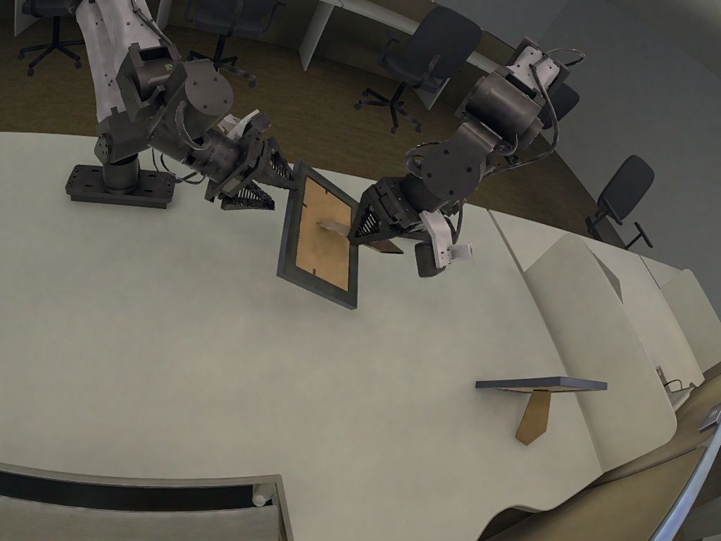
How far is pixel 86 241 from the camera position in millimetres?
464

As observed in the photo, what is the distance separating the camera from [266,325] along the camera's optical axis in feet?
1.742

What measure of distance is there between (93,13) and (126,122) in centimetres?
18.3

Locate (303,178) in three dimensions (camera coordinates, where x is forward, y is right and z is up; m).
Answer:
(0.529, -0.084, 0.136)

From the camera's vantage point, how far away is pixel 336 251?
54.2cm

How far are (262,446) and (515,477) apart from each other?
43.3 centimetres

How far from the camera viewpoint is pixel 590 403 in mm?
696

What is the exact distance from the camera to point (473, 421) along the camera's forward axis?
1.894ft

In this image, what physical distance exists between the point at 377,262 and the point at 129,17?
0.588 metres

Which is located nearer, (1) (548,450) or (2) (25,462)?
(2) (25,462)

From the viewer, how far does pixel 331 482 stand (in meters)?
0.426

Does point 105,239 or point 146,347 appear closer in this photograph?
point 146,347

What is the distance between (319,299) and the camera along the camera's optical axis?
0.602 meters

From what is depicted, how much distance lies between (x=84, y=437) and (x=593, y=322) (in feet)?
3.105

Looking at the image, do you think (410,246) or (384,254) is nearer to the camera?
(384,254)

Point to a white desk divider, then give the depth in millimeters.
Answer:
[567, 288], 789 millimeters

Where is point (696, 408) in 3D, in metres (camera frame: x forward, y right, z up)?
(0.809, 1.131, -0.465)

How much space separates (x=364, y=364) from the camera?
1.844 feet
